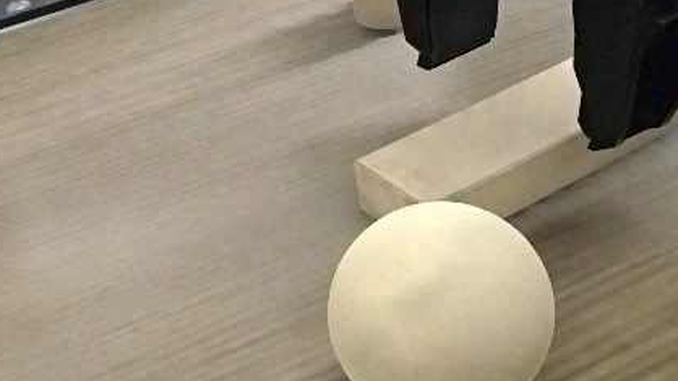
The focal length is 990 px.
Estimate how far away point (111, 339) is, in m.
0.23
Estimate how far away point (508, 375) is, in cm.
16.9
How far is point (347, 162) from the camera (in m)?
0.27
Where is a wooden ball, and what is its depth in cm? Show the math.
Position in the image: (412, 278)
Edges: (327, 312), (554, 312)
Span in the image = 554 - 327 = 227 px
Actual span ≈ 4.0 cm
Depth = focal length × actual span / span in the image = 990 × 4.0 / 227 = 17.4 cm
